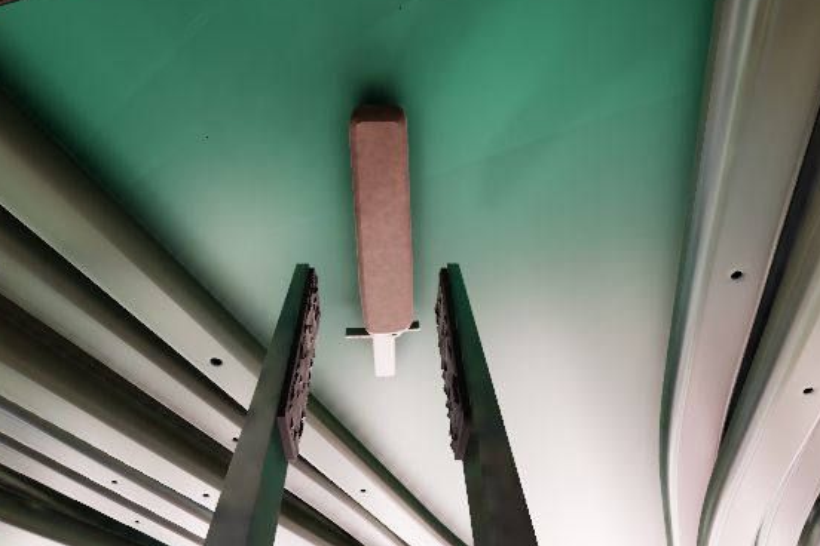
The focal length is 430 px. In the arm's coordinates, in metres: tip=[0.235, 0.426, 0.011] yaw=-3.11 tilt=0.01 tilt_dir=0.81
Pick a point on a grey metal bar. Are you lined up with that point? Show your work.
Grey metal bar: at (40, 172)
Going straight down, the gripper lands at: (379, 254)
Gap right in the picture ≈ -0.108 m
Gap up in the picture ≈ 0.038 m
Picture right, in the arm's axes = (cos(yaw), sin(yaw)) = (cos(-3.11), sin(-3.11)) = (-1.000, -0.032)
Picture up, in the arm's axes = (-sin(yaw), cos(yaw)) = (0.032, -1.000)
Move = gap right × picture right + gap up × picture up = -0.108 × (-1.000, -0.032) + 0.038 × (0.032, -1.000) = (0.109, -0.035) m
Target = tip + move = (0.235, 0.426) + (0.109, -0.035) = (0.344, 0.391) m
Distance to move = √(0.109² + (-0.035)²) = 0.114 m
Lined up (within 0.02 m)? 0.114 ≥ 0.02, so no
